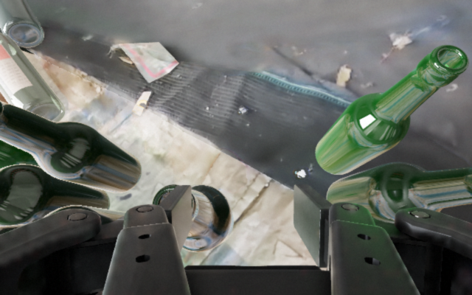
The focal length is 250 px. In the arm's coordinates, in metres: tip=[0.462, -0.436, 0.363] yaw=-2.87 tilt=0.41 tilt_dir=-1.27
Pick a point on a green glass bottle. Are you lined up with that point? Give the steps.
Green glass bottle: pixel (68, 150)
Spot straight below the gripper: (240, 217)
Offset right in the image: about -0.182 m
Offset up in the image: about 0.063 m
Image right, in the arm's axes = (cos(yaw), sin(yaw)) = (cos(-2.87), sin(-2.87)) = (-0.963, -0.268)
Image up, in the arm's axes = (-sin(yaw), cos(yaw)) = (0.268, -0.963)
Move = offset right * image right + offset up * image up = -0.182 * (-0.963, -0.268) + 0.063 * (0.268, -0.963) = (0.192, -0.012) m
Goal = tip + move = (0.462, -0.436) + (0.192, -0.012) = (0.654, -0.448) m
Length of the move = sqrt(0.192^2 + (-0.012)^2) = 0.192 m
Lined up (within 0.02 m)? 0.192 >= 0.02, so no
